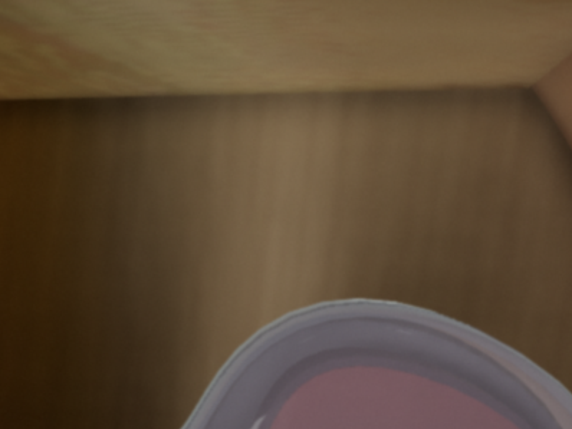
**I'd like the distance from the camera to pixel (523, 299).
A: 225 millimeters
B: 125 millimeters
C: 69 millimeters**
A

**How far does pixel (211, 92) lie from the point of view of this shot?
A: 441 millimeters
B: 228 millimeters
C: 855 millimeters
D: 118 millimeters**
B

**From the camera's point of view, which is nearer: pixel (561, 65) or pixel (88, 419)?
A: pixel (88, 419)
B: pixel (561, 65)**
B

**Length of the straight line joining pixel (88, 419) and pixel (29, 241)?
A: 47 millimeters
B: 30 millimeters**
A

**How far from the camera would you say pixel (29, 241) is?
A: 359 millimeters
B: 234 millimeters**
B

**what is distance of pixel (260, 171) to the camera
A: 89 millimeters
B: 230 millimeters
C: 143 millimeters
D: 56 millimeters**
B

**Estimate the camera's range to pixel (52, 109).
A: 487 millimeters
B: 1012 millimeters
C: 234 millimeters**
C

